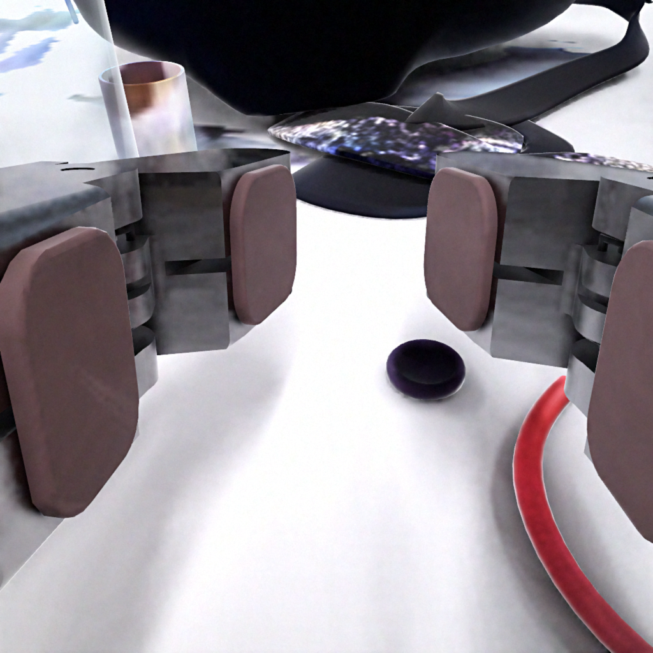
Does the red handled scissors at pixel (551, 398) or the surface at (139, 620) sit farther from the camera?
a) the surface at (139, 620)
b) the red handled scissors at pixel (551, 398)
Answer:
b) the red handled scissors at pixel (551, 398)
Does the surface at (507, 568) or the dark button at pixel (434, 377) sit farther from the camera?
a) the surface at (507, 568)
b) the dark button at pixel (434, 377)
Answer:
b) the dark button at pixel (434, 377)
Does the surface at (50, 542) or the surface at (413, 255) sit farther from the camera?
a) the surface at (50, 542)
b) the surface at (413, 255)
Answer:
b) the surface at (413, 255)
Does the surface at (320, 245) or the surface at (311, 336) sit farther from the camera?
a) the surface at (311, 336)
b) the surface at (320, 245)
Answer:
b) the surface at (320, 245)
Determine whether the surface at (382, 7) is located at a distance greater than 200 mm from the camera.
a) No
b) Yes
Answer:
b) Yes
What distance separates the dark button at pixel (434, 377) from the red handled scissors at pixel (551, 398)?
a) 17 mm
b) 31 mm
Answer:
b) 31 mm
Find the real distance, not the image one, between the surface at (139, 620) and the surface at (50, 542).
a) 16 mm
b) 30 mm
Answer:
b) 30 mm
